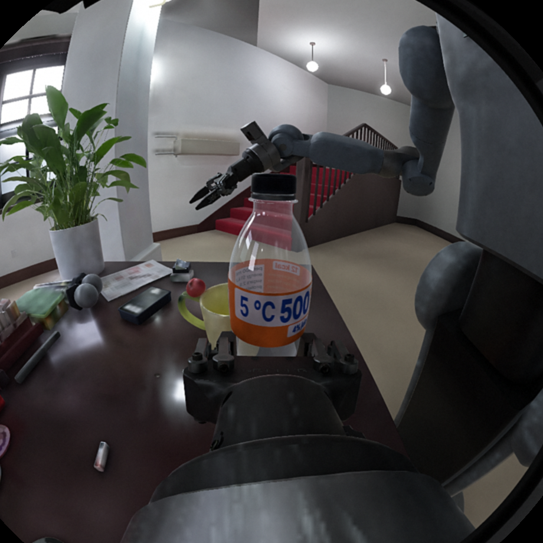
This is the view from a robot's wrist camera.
The camera depth at the white printed paper at pixel [153, 272] is 23.9 in.
From the viewpoint of this photo, the black rectangular container at pixel [161, 298] is 17.9 in away.
From the look of it, pixel [83, 433] is 7.2 in from the camera.
Pixel [489, 334] lies at a distance from the potted plant at pixel [85, 253] of about 31.8 in.
